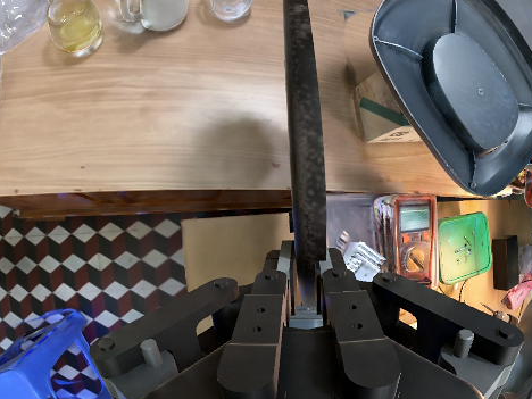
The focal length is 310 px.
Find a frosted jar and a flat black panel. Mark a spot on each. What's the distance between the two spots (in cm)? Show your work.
Frosted jar: pixel (169, 3), depth ≈ 31.8 cm
Flat black panel: pixel (297, 91), depth ≈ 11.4 cm
Gap in the image plane ≈ 28.1 cm
Depth gap = 31.8 − 11.4 = 20.4 cm
Total distance = √(gap in the image plane² + depth gap²) = √(28.1² + 20.4²) = 34.7 cm
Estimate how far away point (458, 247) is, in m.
0.551
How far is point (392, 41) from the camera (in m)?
0.333
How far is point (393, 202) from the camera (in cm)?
42.4
